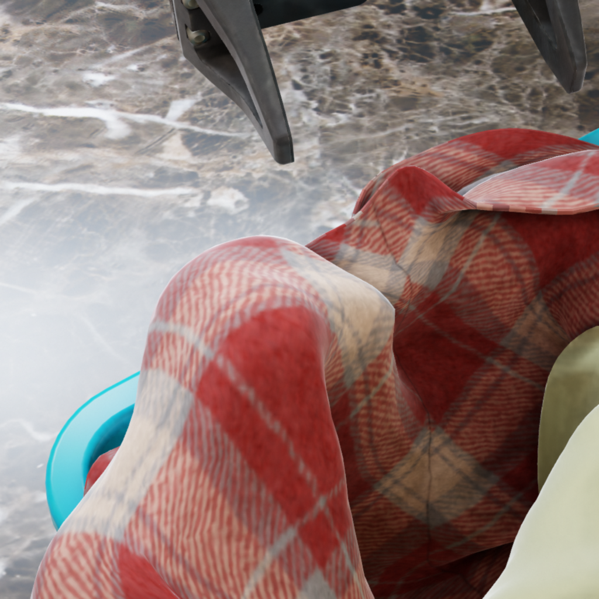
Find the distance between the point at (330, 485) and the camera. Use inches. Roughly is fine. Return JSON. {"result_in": 16}
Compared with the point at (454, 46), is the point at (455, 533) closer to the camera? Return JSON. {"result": true}
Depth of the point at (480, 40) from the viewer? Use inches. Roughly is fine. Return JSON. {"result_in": 28}
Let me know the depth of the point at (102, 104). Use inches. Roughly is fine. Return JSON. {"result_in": 28}
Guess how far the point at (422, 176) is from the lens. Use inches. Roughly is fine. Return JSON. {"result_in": 20}
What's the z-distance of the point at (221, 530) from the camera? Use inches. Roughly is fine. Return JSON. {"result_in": 16}
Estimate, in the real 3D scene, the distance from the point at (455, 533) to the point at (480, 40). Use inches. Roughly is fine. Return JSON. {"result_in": 10}
